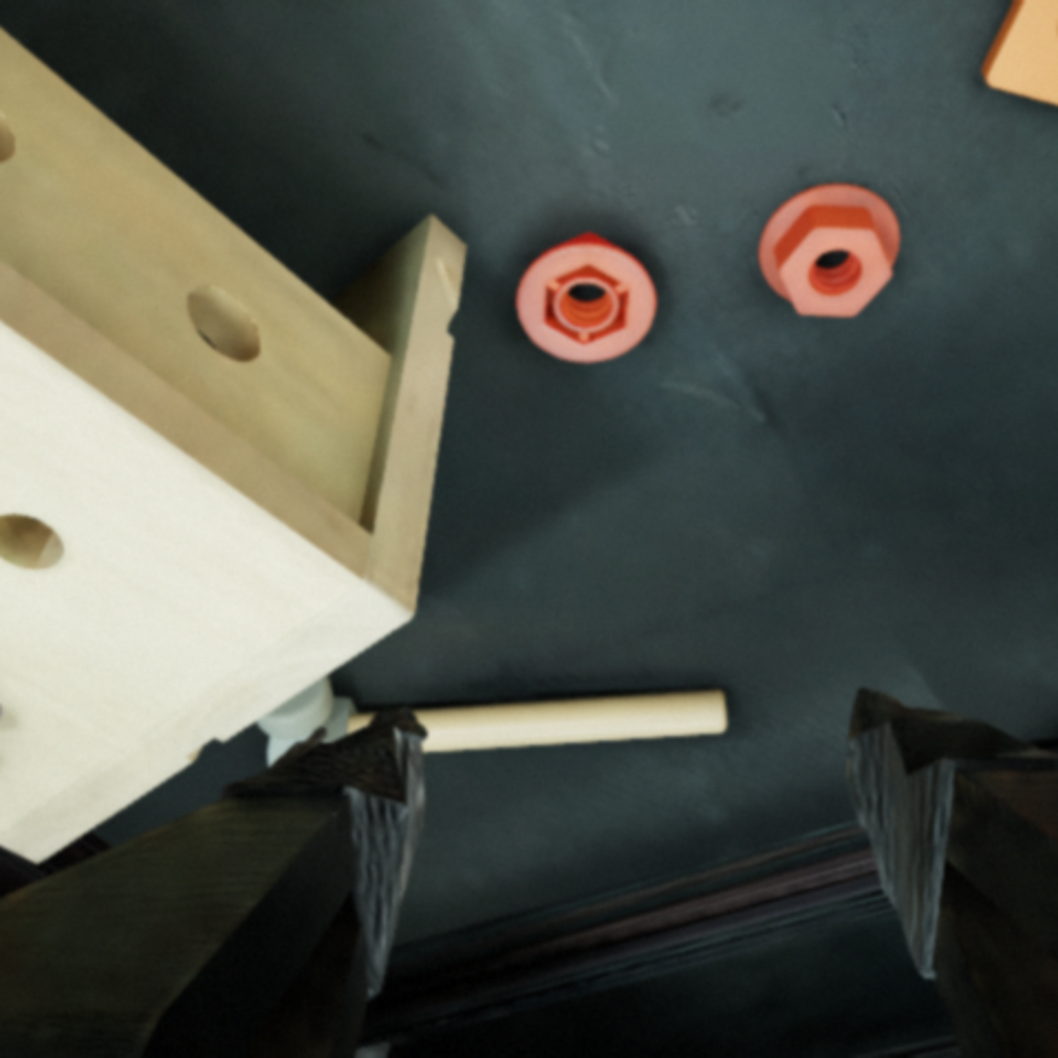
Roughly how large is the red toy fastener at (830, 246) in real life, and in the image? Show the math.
Actual size ≈ 3.4 cm
Edge pixels: (784, 298), (876, 196)
Apparent size = sqrt((876 - 784)^2 + (298 - 196)^2) = 137 px
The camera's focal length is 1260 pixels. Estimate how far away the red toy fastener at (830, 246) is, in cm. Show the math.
Distance = focal length * actual size / apparent size = 1260 * 3.4 / 137 = 31.3 cm
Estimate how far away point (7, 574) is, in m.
0.223
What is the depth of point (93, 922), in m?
0.085
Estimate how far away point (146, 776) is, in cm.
26.2
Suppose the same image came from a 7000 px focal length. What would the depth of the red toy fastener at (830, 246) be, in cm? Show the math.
Distance = focal length * actual size / apparent size = 7000 * 3.4 / 137 = 173.7 cm
